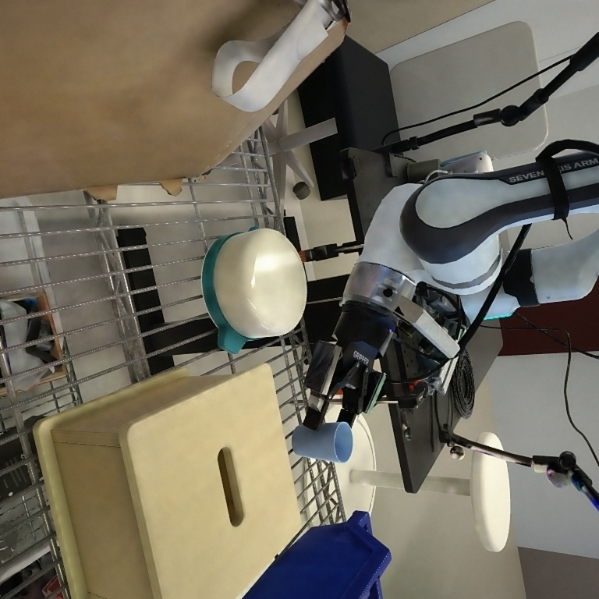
Input: how far away is the white strap at column 287, row 51 from the camera in this shot
Output: The camera is 13.2 in from the white strap at column 287, row 51.
Input: How much more distant than the spot at pixel column 207, row 285 is the round stool at column 483, row 483?
Output: The gap is 41.6 in.
Input: The light blue cup at column 337, row 438 or the wooden box at column 157, row 479: which one is farther away from the camera?
Output: The light blue cup.
